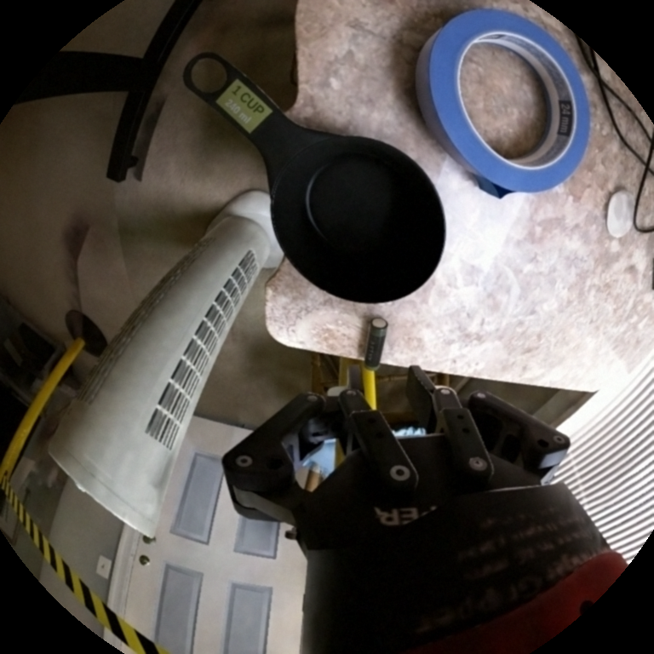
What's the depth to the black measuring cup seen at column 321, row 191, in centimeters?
14.0 centimeters or so.

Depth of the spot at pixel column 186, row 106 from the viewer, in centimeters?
I'd say 45.8 centimeters.

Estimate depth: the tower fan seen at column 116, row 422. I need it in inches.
Roughly 8.4 inches.

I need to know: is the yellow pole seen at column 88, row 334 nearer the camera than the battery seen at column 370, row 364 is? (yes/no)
No

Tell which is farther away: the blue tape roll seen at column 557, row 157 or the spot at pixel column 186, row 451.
I'd go with the spot at pixel column 186, row 451.

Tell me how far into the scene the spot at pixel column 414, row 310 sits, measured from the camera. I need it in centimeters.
I'd say 19.7 centimeters.

